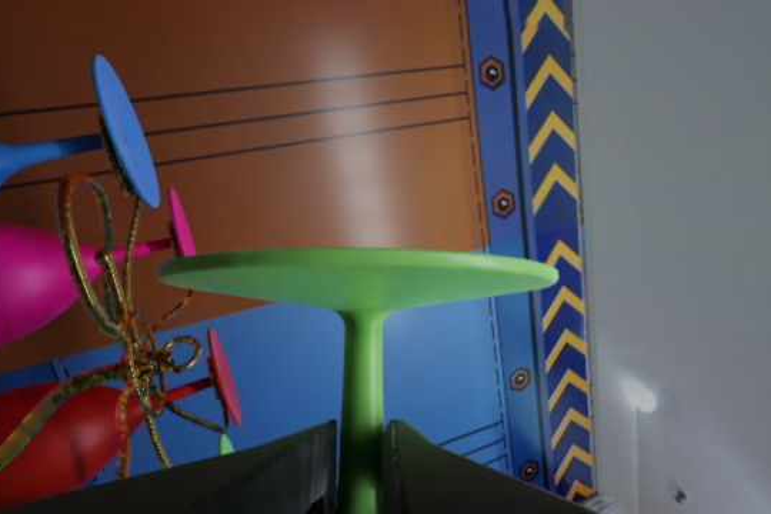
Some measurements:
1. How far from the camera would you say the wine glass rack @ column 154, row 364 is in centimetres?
~23.3cm
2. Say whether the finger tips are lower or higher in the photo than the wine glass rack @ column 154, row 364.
lower
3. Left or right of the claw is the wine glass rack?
left
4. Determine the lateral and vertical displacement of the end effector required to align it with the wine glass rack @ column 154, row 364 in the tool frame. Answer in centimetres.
left 12.0cm; down 3.1cm
